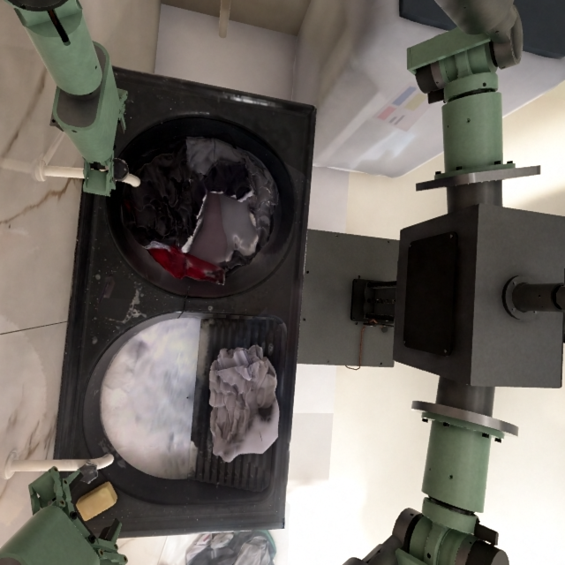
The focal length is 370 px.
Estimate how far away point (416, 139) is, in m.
1.479
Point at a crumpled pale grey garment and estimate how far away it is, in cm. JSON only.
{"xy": [244, 430], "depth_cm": 90.7}
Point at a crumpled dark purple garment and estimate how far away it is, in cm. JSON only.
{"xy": [222, 179], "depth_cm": 97.8}
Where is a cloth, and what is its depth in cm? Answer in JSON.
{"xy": [221, 541], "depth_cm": 165.6}
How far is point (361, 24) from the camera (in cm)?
99.3
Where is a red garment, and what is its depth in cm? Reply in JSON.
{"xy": [164, 254], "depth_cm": 98.2}
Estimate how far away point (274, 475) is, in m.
0.954
